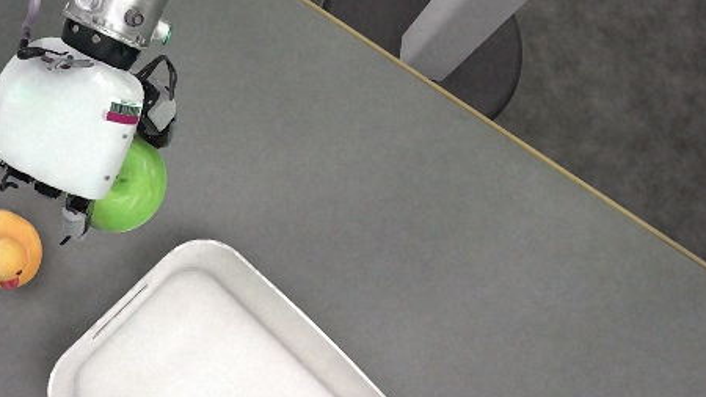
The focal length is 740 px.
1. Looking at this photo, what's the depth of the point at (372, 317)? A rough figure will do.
78 centimeters
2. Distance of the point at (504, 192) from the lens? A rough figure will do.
86 centimeters
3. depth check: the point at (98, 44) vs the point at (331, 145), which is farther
the point at (331, 145)
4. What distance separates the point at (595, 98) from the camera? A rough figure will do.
190 centimeters
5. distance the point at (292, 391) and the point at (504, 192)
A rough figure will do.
33 centimeters
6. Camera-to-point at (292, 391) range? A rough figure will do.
73 centimeters
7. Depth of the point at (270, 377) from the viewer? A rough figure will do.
73 centimeters
